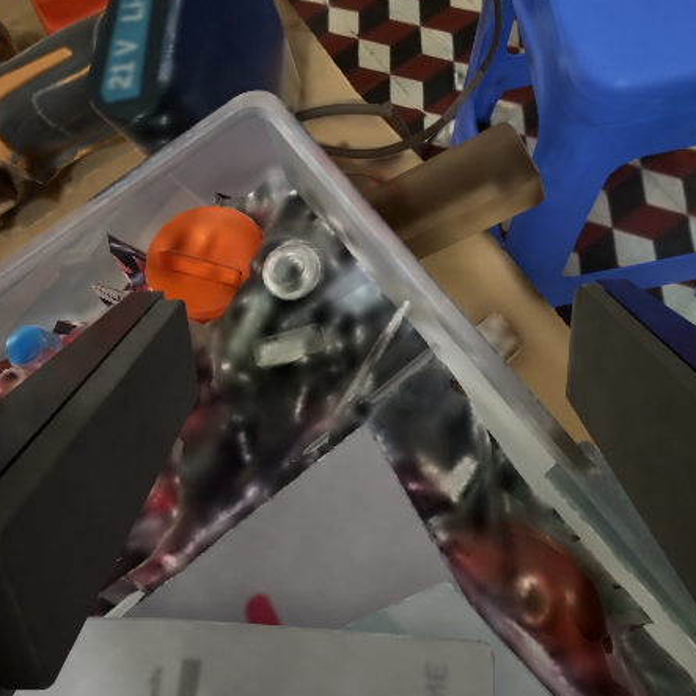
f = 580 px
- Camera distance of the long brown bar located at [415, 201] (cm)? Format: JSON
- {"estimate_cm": 18.6}
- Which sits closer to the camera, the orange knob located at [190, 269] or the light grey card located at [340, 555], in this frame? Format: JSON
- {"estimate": "light grey card"}
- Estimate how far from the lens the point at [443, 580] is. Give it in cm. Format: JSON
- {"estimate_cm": 10.3}
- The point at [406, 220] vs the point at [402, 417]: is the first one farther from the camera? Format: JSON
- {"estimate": true}
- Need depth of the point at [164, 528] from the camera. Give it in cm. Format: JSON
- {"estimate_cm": 12.6}
